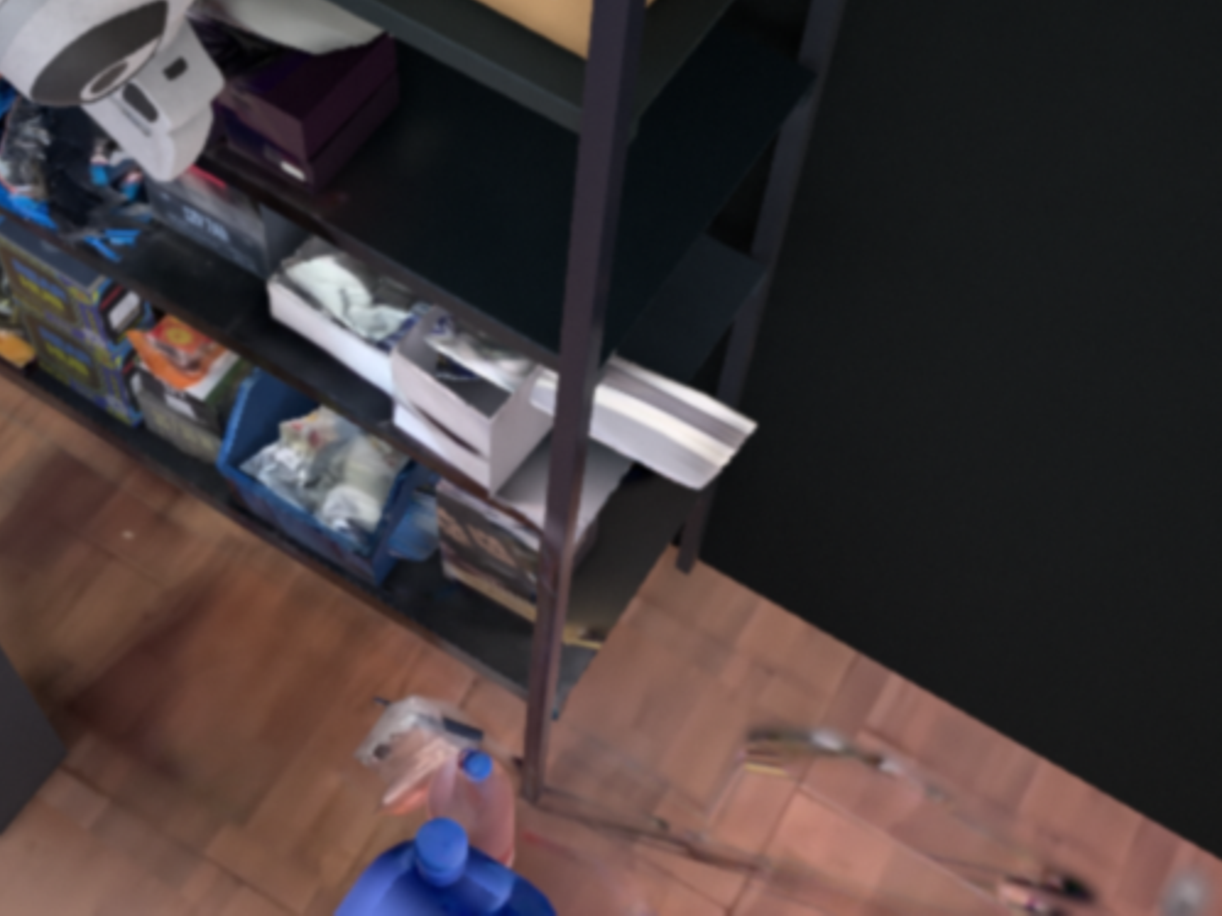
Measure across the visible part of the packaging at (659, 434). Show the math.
True size: about 9.0 cm
Edge pixels: (644, 465), (685, 386)
Size in the image = sqrt((685 - 644)^2 + (465 - 386)^2) = 89 px
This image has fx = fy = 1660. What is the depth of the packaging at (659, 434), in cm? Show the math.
Distance from the camera = focal length * true size / size in the image = 1660 * 9.0 / 89 = 167.9 cm
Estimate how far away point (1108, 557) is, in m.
1.929
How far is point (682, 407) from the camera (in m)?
1.631
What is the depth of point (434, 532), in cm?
209.1
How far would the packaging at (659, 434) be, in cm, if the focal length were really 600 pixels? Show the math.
Distance from the camera = focal length * true size / size in the image = 600 * 9.0 / 89 = 60.7 cm
